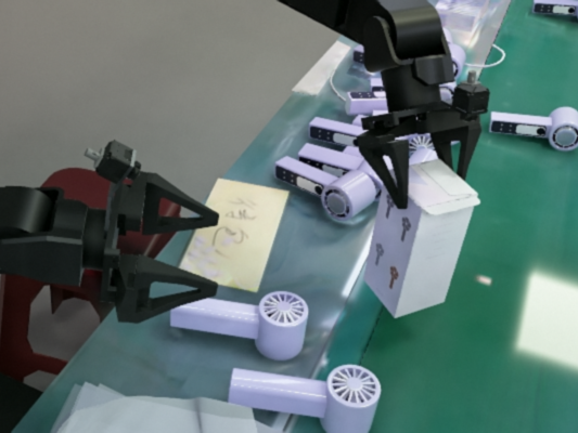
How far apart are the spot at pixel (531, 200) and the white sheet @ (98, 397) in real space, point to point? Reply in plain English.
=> About 0.739m, straight-line.
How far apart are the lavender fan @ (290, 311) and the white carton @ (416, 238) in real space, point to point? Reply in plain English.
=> About 0.166m, straight-line.
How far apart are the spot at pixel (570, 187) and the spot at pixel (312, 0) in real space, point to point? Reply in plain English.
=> About 0.602m, straight-line.
